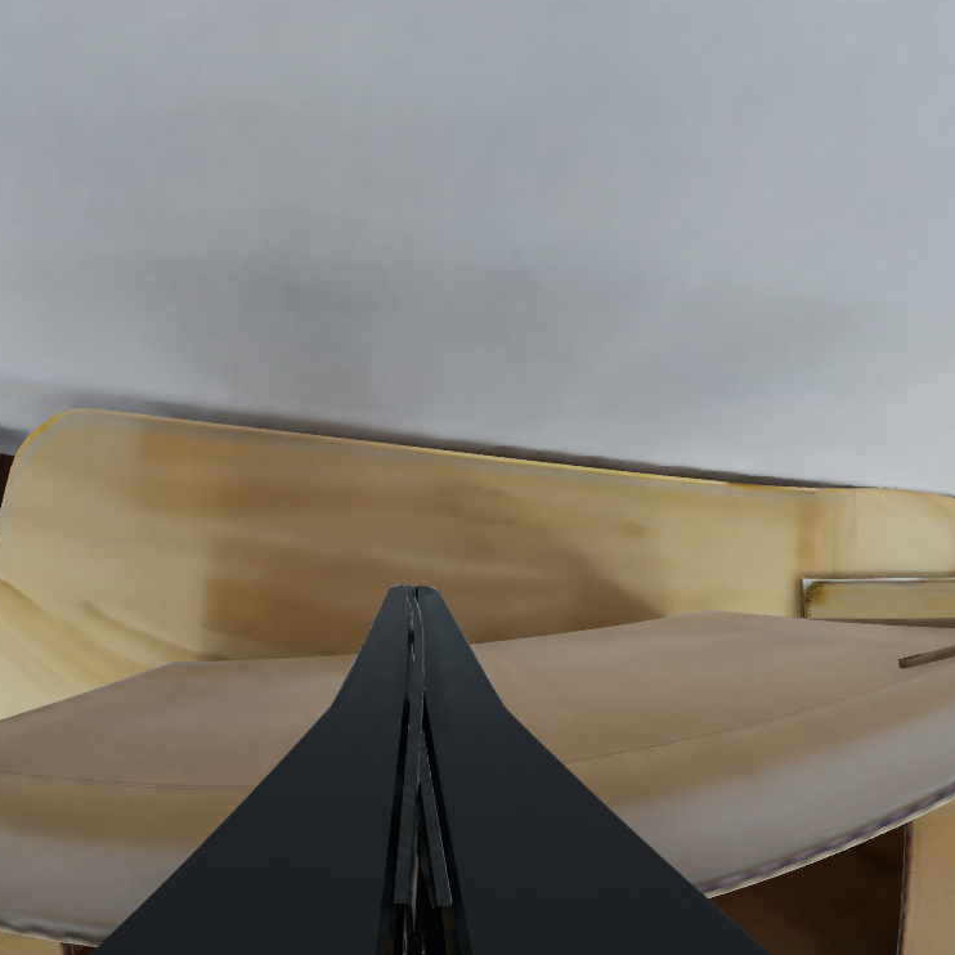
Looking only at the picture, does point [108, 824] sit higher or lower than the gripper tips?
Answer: Lower.
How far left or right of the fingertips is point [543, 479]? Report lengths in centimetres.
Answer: Right 11.0cm.
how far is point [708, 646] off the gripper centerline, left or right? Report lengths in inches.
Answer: Right 5.4in.
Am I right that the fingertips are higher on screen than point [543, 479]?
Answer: No.
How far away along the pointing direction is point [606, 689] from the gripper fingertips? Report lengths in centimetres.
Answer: 7.4cm.
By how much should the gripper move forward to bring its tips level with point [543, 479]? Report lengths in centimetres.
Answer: 34.0cm.
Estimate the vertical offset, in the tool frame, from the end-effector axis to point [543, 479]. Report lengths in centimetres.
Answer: Down 20.1cm.
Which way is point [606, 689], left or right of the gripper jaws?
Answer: Right.
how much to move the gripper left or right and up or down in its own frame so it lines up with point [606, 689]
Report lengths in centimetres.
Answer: Right 7.2cm; down 11.3cm.
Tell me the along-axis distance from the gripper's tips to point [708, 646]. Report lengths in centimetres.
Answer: 11.7cm.
